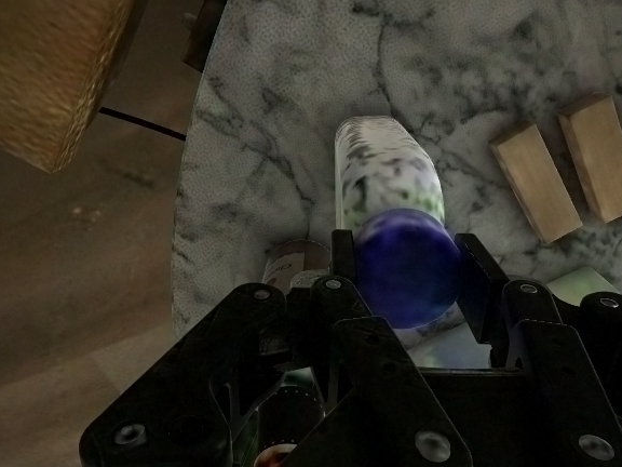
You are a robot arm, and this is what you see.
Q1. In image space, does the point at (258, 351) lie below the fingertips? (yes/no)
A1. Yes

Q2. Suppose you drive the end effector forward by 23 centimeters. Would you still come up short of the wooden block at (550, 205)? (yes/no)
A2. No

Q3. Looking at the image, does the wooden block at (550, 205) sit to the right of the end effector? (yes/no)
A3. Yes

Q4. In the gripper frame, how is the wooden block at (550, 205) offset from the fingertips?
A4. 11.1 centimeters right, 2.4 centimeters down, 11.3 centimeters forward

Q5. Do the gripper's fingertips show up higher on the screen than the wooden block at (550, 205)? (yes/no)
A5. No

